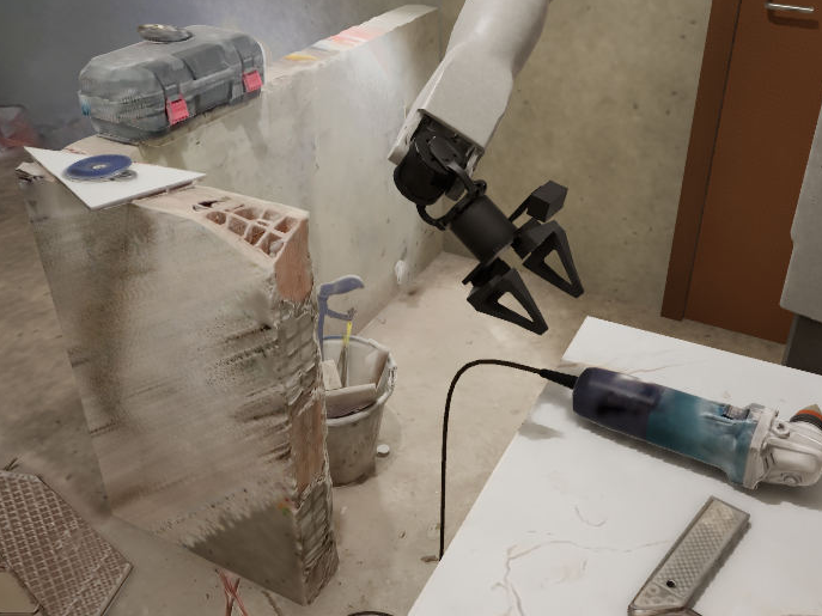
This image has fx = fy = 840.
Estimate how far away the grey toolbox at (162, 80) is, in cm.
172.1
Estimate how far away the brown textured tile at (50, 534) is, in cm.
184.8
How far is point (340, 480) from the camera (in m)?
2.044
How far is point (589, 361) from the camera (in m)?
1.057
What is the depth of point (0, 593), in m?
1.788
